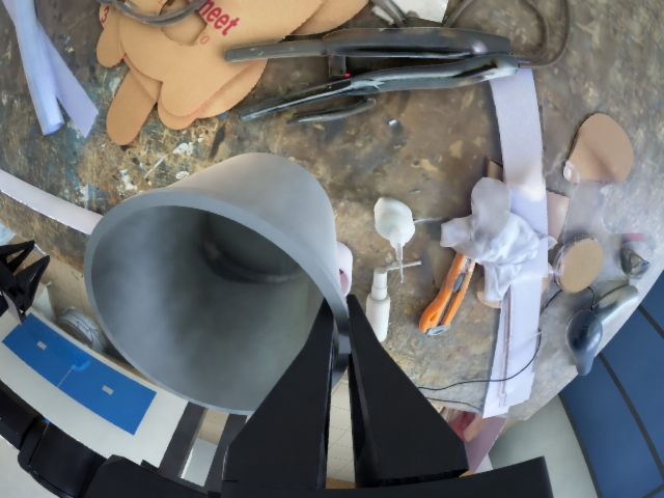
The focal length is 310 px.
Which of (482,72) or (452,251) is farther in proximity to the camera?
(452,251)

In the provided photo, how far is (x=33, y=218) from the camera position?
0.444 meters

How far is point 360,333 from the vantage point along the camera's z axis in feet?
0.310

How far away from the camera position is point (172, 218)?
0.165 metres

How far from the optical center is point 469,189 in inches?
14.16

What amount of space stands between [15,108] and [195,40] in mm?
443

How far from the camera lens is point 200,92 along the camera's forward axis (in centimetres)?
31.9

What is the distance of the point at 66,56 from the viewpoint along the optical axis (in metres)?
0.298

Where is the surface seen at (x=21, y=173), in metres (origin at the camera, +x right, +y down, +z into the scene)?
(-0.623, -0.151, 0.398)

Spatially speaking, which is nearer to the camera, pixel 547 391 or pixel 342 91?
pixel 342 91

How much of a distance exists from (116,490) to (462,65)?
2.279ft

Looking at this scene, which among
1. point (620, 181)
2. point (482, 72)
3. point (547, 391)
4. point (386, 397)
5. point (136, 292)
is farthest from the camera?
point (547, 391)

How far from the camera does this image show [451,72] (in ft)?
0.871

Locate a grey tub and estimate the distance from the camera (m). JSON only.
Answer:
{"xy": [241, 239], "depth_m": 0.214}

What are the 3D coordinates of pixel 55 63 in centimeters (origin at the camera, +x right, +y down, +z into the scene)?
(-43.9, -29.4, 29.8)

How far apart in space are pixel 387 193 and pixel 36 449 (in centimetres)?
66.1

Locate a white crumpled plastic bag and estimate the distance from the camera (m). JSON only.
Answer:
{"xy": [473, 239], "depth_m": 0.359}

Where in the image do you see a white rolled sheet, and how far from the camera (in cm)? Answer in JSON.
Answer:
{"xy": [52, 109], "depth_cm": 31.4}

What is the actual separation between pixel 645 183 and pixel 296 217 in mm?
553

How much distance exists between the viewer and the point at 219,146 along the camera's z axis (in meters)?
0.362
